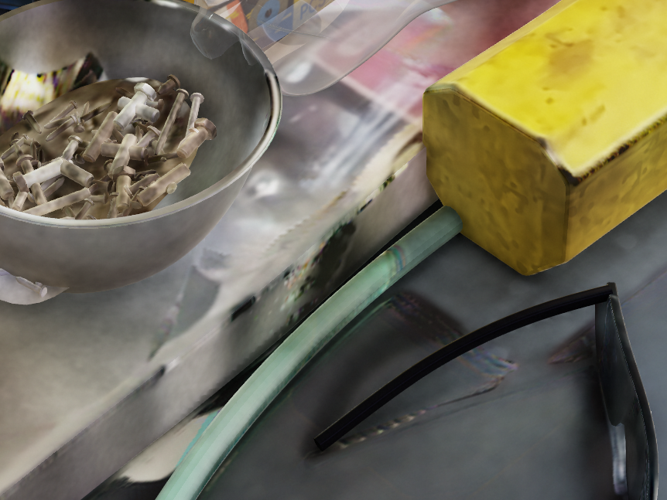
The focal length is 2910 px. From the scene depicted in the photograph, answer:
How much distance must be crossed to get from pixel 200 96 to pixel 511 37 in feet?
0.52

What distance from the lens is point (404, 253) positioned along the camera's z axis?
54.33 inches

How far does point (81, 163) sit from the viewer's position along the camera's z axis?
4.361 ft

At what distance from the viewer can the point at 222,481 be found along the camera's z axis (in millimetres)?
1297

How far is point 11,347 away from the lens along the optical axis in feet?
4.25

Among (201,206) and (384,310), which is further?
(384,310)

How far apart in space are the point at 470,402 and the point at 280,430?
0.09 metres

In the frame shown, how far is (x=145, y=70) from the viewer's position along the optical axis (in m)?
1.37

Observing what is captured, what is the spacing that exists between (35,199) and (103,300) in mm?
56

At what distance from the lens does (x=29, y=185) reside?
1323 millimetres

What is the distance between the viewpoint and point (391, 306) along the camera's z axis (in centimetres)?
137.5

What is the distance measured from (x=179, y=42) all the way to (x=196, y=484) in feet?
0.71

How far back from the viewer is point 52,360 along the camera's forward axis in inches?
50.79

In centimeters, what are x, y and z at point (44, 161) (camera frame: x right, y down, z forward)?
(-13.3, -4.0, 133.4)

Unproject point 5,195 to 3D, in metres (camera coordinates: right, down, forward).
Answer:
(-0.149, -0.025, 1.320)

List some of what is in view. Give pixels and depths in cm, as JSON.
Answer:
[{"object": "black sunglasses", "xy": [611, 358], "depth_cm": 132.6}, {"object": "green hose", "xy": [371, 285], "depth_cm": 136.6}]

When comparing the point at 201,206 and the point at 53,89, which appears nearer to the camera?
the point at 201,206
